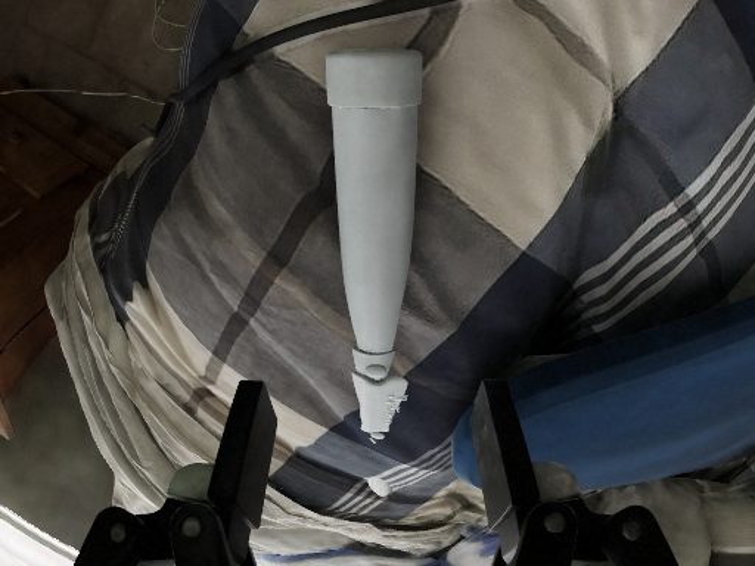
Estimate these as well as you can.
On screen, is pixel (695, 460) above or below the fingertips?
In the image, pixel (695, 460) is below the fingertips.

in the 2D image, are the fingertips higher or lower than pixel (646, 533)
In the 2D image, the fingertips appear higher than pixel (646, 533).

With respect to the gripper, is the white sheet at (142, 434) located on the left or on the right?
Left, that's it.

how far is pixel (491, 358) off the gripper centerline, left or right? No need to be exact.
Roughly 6 centimetres right for pixel (491, 358).

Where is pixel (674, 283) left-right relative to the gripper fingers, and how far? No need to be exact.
Roughly 15 centimetres right for pixel (674, 283).

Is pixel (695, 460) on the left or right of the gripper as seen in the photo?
Right, no doubt.

